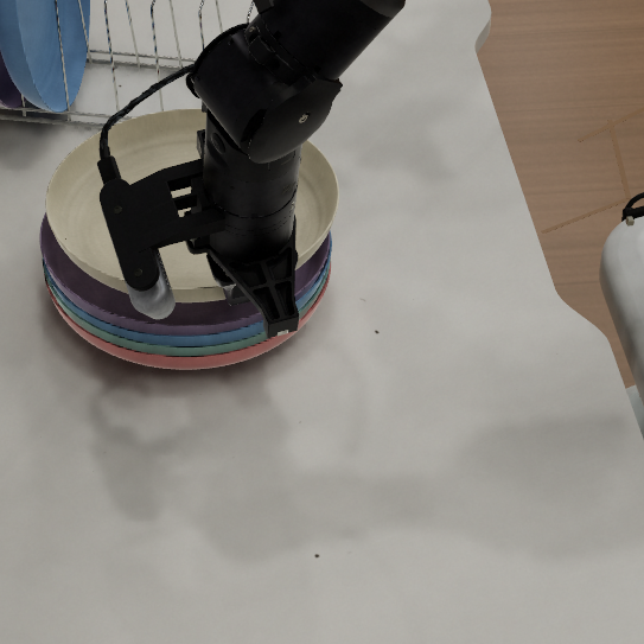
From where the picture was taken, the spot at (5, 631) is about 4 feet away.
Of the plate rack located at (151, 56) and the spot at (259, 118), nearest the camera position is the spot at (259, 118).
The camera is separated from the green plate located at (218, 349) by 5 feet.
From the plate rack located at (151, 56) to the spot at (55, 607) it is 2 feet.
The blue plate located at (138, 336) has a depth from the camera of 5 feet.
